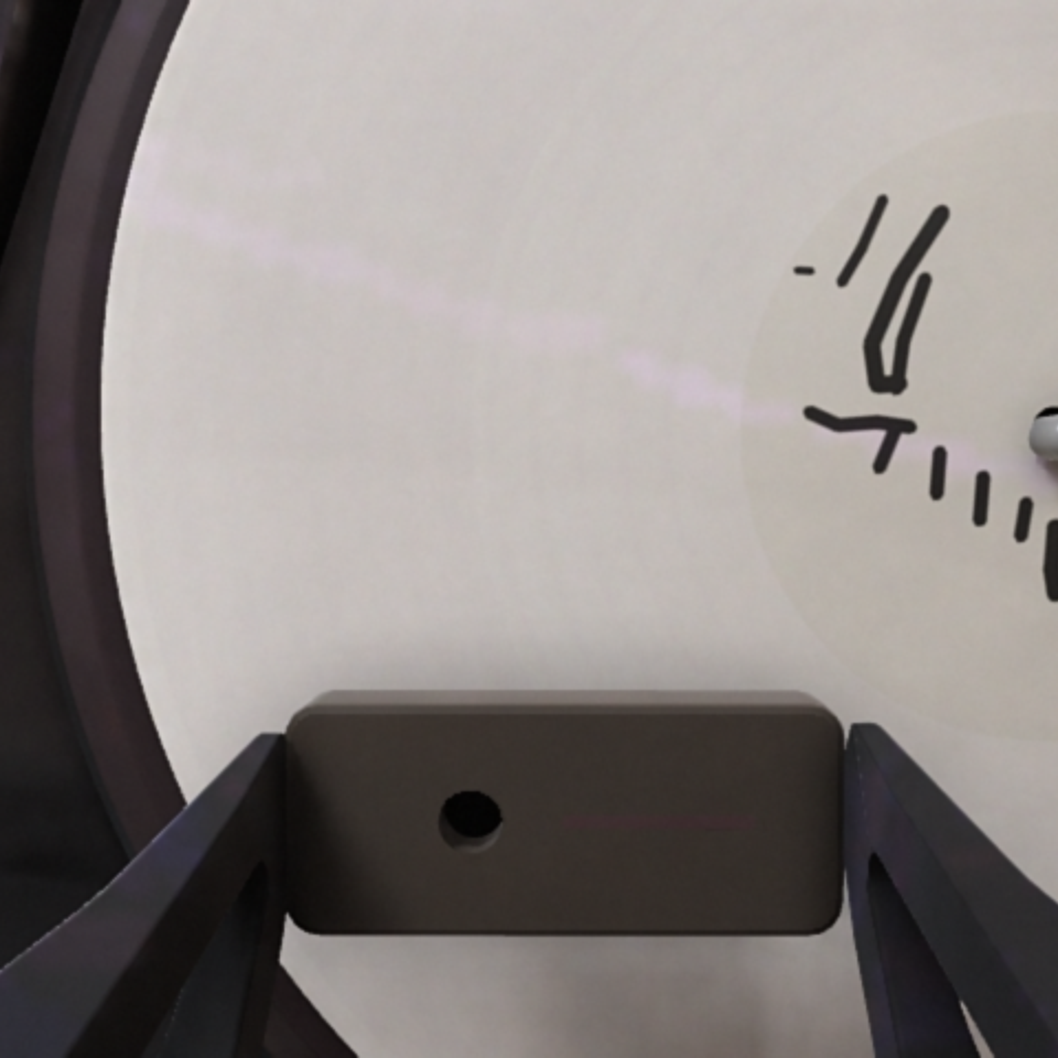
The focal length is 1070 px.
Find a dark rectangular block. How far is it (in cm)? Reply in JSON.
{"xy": [446, 790], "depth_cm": 13.0}
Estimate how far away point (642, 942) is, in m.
0.172
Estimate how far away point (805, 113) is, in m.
0.165
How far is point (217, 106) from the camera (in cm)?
16.5
